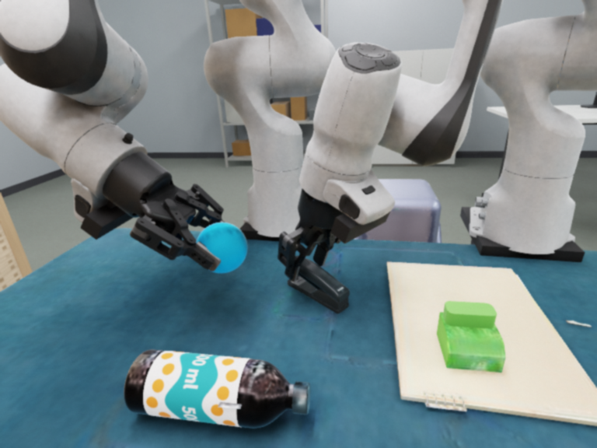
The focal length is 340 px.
Need to know how much deeper the black stapler at x=311, y=274 is than the beige notepad at x=532, y=376. No need to be exact.
=> About 0.14 m further away.
Need to know how much deeper the blue ball at x=223, y=238 is than the dark brown bottle at x=246, y=387. No need to be exact.
=> About 0.09 m further away.
Need to know how much deeper the spot at x=250, y=8 is than the spot at x=476, y=314. No need to be exact.
=> About 0.19 m further away.
Need to know how much deeper the spot at x=530, y=180 is than the green toy block at x=456, y=326. No need to be exact.
=> About 0.18 m further away.
Is the camera more than 0.3 m away from the spot at x=314, y=172?
=> Yep
I'd like the distance from the camera to the spot at x=483, y=311. No need to be exact.
=> Its depth is about 0.42 m.
What's the camera's distance to the spot at x=335, y=122? No need to be exact.
=> It's roughly 0.39 m from the lens.
What's the depth to the spot at x=455, y=331? No need to be exact.
=> 0.42 m, roughly.
